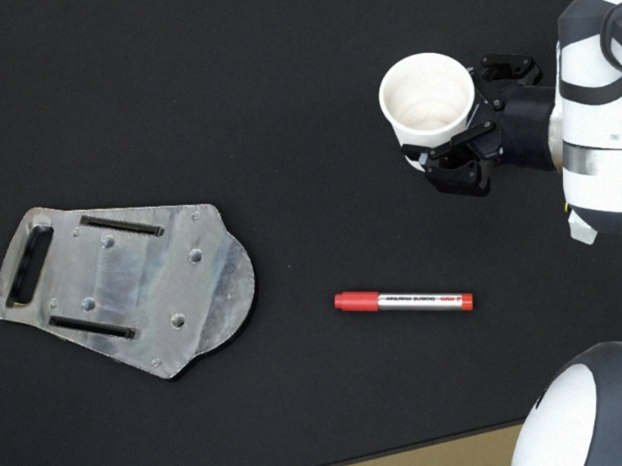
Question: For my lab report, what is the width of the metal plate? [centimetres] A rough figure will do. Format: JSON
Answer: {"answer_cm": 17}

Question: Estimate depth: the white cup. [centimetres] A rough figure will do. Format: JSON
Answer: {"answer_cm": 101}

Question: Quick check: how far is the white cup at (434, 100) from the metal plate at (139, 267)? [centimetres] A rough figure will do. Format: JSON
Answer: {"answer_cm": 36}

